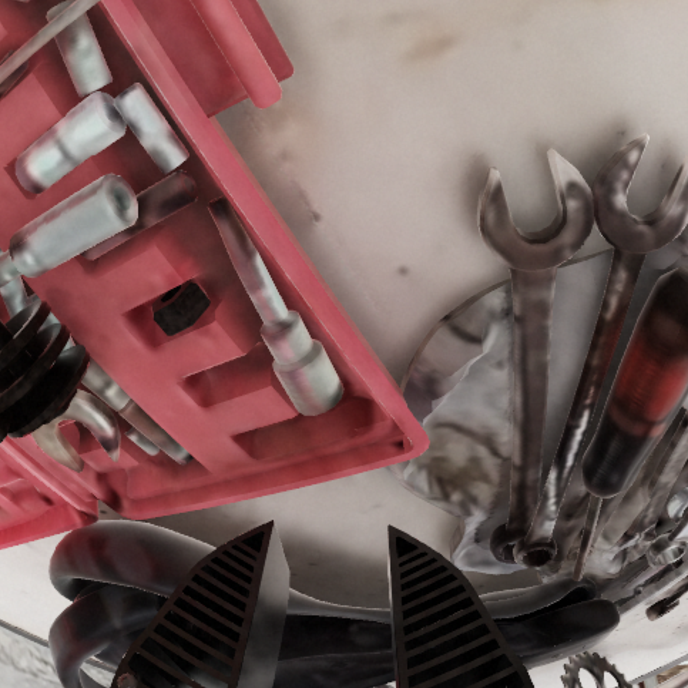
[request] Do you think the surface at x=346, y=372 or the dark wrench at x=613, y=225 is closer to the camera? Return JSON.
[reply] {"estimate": "dark wrench at x=613, y=225"}
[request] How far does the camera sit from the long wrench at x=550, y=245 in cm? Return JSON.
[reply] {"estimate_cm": 12.0}
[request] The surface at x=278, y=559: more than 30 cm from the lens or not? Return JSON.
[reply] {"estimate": false}
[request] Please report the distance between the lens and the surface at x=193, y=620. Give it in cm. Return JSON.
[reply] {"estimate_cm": 9.1}
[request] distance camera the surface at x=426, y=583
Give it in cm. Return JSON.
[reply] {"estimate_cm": 9.6}
